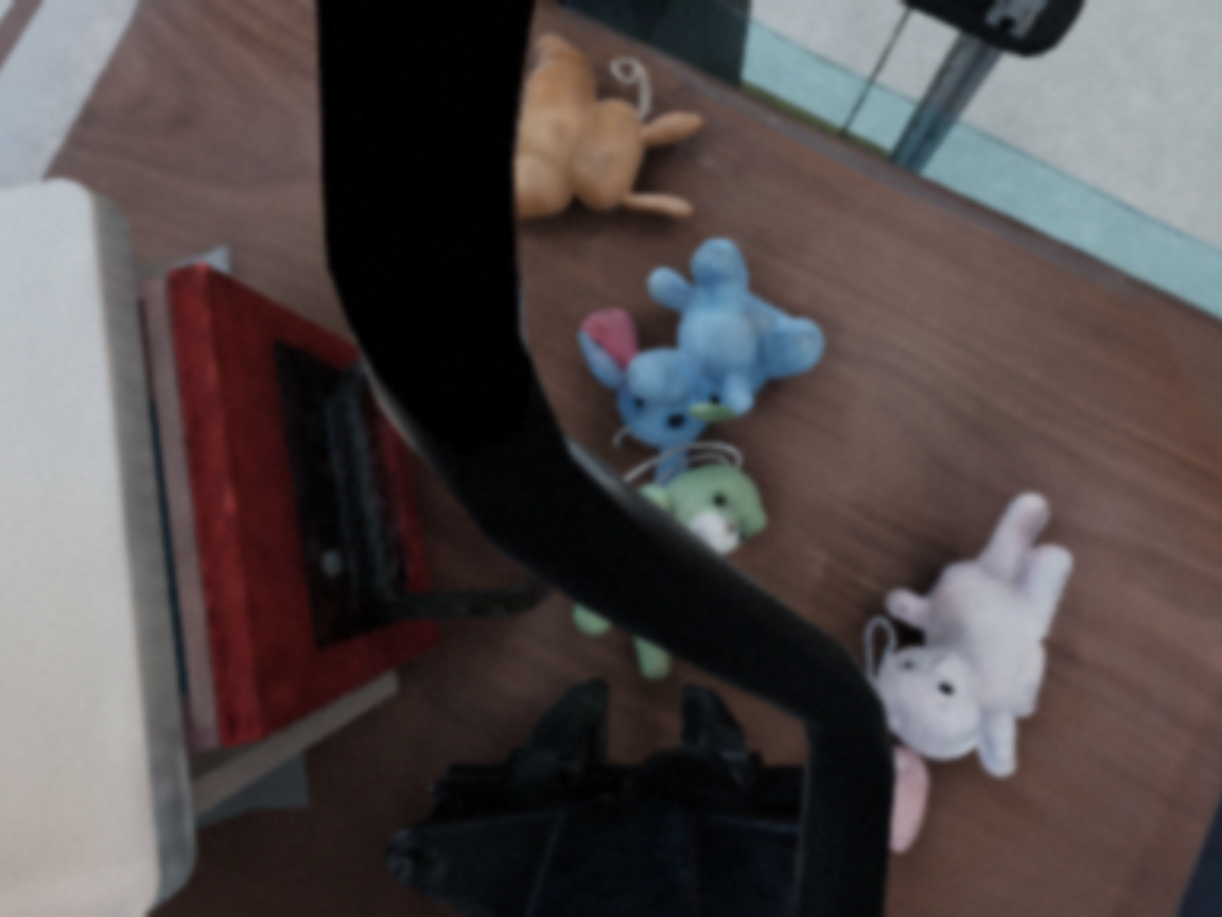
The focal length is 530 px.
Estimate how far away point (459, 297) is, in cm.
1.9
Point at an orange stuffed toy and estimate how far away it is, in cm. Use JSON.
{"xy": [603, 141], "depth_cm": 19.5}
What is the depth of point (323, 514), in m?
0.15
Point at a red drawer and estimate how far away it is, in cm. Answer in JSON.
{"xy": [319, 597], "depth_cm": 14.0}
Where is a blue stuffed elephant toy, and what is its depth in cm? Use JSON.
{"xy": [739, 358], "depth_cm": 18.1}
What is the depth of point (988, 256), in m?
0.21
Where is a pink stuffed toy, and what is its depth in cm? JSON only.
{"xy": [927, 705], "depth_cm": 16.8}
